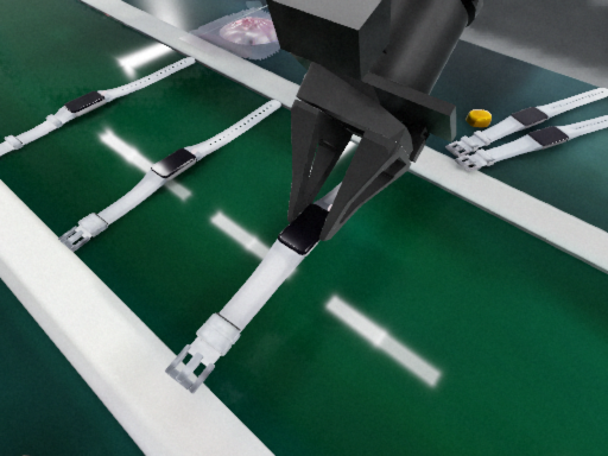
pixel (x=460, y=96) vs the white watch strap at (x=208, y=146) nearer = white watch strap at (x=208, y=146)
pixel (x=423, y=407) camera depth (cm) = 22.8
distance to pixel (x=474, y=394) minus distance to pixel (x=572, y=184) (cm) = -12.2
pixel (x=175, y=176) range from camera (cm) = 34.2
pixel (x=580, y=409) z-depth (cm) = 23.1
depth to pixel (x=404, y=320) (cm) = 26.5
